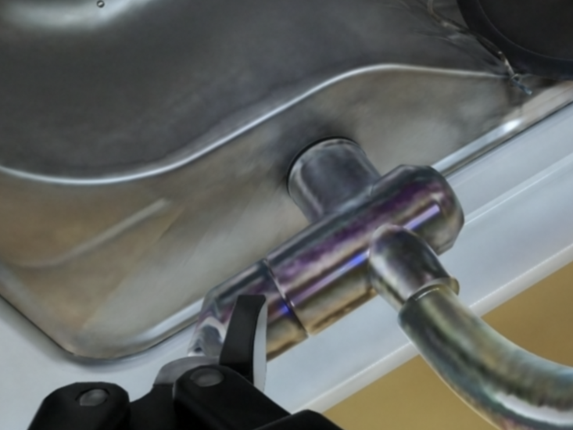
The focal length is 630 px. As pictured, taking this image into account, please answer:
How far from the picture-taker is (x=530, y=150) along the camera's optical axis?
434 mm

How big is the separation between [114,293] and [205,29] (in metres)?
0.186

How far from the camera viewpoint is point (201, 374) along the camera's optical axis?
0.366 feet

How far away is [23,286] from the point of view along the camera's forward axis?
0.349m

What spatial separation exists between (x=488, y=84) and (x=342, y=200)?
14.8 centimetres

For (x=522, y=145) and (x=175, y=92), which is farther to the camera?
(x=522, y=145)

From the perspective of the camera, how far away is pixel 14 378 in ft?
1.228

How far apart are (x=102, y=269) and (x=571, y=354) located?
0.935ft

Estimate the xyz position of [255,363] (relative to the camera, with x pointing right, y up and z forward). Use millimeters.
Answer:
(-6, -29, 127)

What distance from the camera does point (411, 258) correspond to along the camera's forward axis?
0.298 metres

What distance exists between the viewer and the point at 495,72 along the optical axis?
0.405 metres

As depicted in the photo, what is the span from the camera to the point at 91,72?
424mm

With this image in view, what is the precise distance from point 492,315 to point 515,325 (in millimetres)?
16

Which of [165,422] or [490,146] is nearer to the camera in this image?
[165,422]

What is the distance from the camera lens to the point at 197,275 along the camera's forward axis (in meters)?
0.399

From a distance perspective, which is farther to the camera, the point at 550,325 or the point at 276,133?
the point at 550,325

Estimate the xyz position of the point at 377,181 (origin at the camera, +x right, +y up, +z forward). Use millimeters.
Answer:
(48, 18, 331)

